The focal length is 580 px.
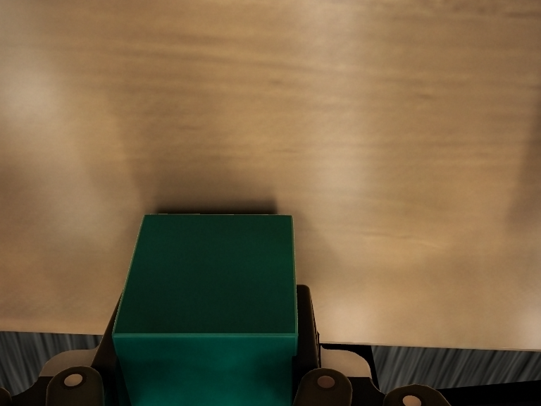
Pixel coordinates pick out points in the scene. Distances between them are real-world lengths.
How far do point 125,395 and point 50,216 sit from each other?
2.42 inches

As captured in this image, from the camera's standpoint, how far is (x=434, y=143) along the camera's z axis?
16.4 centimetres

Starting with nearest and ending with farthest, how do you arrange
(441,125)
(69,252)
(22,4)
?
(22,4) < (441,125) < (69,252)

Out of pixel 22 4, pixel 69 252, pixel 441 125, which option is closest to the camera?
pixel 22 4

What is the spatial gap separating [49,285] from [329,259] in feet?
0.31

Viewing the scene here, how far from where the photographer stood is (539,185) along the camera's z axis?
6.86 inches

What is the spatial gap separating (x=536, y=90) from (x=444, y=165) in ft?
0.10

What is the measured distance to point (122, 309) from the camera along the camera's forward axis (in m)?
0.14

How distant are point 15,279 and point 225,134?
9.3cm

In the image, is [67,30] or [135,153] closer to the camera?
[67,30]

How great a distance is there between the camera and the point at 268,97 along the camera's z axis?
0.503 feet

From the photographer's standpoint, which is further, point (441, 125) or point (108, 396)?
point (441, 125)

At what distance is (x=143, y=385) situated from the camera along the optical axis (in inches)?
5.89

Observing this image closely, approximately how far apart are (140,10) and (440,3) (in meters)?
0.07

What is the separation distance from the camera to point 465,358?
75.65 inches

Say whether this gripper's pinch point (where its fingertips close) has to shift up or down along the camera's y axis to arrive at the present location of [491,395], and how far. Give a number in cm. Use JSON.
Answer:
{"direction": "down", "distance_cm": 7.5}

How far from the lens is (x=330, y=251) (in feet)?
0.62

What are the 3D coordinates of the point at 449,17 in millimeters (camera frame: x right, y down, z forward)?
(43, -45, 140)

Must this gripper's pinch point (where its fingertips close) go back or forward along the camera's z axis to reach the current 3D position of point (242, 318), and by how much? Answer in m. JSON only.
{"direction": "back", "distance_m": 0.038}

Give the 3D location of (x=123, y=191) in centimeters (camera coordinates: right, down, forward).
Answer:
(-4.3, -0.3, 17.3)

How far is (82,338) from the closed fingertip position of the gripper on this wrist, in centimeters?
176.4

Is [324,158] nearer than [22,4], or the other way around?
[22,4]

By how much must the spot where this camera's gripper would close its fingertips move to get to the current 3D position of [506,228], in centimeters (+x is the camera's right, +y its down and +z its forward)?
(9.1, -2.4, 0.7)

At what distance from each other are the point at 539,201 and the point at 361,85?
2.80 inches

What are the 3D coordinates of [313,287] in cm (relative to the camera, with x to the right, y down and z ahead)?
(1.5, 2.9, 20.2)

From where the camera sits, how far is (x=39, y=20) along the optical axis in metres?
0.14

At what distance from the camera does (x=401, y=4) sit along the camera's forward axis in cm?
13.8
